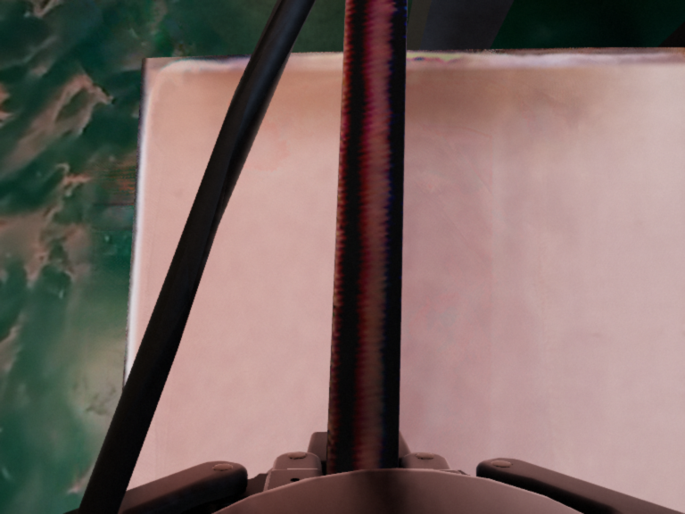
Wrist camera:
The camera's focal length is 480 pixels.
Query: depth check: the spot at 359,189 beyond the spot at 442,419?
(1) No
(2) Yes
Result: (1)
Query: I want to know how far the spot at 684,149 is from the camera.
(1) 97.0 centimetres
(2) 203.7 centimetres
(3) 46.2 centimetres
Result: (3)
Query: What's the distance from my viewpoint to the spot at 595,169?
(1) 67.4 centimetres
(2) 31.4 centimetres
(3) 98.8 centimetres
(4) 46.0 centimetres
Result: (4)
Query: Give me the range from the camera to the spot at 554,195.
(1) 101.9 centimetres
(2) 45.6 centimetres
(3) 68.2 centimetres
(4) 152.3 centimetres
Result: (2)
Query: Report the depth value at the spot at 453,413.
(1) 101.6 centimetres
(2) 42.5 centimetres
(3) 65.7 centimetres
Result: (2)
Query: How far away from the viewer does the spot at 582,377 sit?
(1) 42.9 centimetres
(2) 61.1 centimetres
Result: (1)
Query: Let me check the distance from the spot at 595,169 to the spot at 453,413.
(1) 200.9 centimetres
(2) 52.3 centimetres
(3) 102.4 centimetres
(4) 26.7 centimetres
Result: (4)
